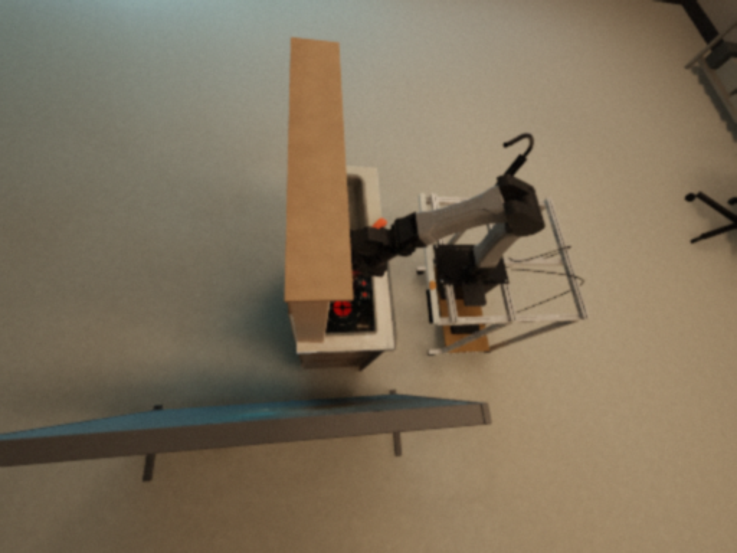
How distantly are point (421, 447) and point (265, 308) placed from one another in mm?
974

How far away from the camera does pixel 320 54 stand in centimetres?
77.1

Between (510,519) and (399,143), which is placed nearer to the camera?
(510,519)

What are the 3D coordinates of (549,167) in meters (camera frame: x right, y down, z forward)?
(1.243, -0.748, 2.305)

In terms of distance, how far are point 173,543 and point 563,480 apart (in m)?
1.674

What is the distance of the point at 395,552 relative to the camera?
4.463 feet

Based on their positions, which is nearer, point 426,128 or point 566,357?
point 566,357

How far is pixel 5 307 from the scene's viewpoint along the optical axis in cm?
147.5

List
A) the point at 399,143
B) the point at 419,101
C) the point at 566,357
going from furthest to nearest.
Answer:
the point at 419,101 > the point at 399,143 > the point at 566,357

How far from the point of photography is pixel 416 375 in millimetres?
1640

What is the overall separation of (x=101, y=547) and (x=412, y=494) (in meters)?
1.191

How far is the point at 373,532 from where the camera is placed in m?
1.375

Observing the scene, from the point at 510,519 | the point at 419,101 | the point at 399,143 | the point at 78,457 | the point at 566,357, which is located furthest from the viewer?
the point at 419,101

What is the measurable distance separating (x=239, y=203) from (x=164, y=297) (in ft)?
2.016

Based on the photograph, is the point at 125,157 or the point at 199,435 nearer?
the point at 199,435

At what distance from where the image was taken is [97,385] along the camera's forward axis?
141.9 cm

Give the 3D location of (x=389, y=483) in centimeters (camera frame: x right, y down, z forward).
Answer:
(9.0, 89.3, 144.9)

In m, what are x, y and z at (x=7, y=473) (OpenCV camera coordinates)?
(-1.365, 0.744, 1.268)

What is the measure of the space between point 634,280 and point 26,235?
3307 mm

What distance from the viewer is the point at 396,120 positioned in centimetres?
225.3

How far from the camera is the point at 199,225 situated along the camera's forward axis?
175.7 centimetres

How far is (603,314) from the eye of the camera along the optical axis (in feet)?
6.339

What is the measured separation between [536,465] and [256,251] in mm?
1715
